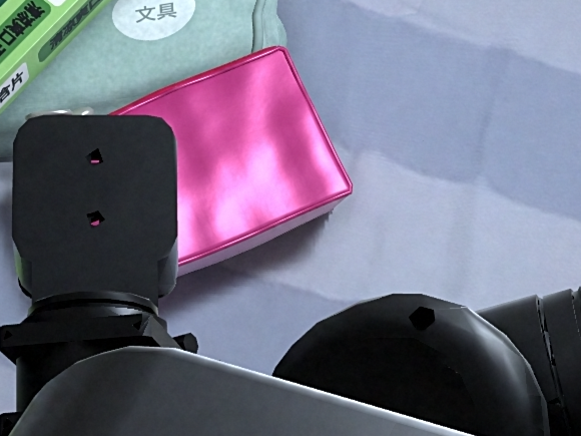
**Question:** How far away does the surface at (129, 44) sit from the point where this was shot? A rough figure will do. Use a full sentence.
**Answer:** From where the picture was taken, the surface at (129, 44) is about 121 cm away.

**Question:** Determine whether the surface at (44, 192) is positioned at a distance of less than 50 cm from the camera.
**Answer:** No.

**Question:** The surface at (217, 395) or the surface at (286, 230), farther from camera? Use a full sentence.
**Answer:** Looking at the surface at (217, 395) and the surface at (286, 230), the one further back is the surface at (286, 230).

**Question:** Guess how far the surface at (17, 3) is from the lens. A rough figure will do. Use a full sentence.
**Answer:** The surface at (17, 3) lies at roughly 119 cm from the camera.

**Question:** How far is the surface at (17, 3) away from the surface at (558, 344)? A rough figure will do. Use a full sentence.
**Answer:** The segment joining the surface at (17, 3) and the surface at (558, 344) has a length of 43 cm.

